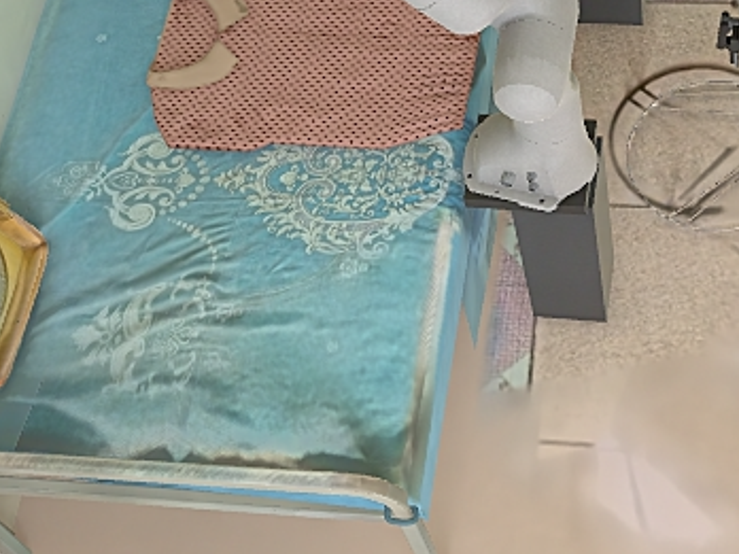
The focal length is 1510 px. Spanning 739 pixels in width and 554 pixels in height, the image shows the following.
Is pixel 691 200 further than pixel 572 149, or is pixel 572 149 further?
pixel 691 200

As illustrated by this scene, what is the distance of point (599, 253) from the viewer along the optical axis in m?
2.634

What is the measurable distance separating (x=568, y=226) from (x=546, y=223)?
3.6 centimetres

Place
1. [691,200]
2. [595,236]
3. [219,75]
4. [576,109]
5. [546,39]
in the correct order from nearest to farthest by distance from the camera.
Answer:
1. [546,39]
2. [576,109]
3. [595,236]
4. [219,75]
5. [691,200]

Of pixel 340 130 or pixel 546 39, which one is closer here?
pixel 546 39

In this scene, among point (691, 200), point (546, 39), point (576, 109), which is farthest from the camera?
point (691, 200)

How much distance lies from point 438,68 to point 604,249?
440 millimetres

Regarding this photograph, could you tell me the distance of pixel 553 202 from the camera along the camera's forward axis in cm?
245.7

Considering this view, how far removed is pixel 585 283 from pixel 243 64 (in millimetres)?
735

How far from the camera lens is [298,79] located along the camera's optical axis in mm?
2699

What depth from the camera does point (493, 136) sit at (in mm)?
2447

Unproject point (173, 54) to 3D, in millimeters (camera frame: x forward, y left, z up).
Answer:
(2787, 361, 410)

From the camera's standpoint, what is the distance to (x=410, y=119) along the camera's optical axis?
261.1cm

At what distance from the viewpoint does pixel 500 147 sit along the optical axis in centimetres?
243.0

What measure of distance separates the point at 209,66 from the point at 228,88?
60 mm

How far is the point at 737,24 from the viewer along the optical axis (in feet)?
6.832

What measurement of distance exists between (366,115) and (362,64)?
0.110 metres

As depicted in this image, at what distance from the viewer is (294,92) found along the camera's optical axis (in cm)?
268.8

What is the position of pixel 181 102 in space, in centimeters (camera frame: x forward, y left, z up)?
(272.2, 33.7, 31.3)

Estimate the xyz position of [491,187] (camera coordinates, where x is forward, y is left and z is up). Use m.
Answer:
(2.493, -0.202, 0.148)

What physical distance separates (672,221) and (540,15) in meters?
0.864

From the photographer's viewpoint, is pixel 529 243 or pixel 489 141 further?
pixel 529 243

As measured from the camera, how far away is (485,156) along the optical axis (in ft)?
8.047
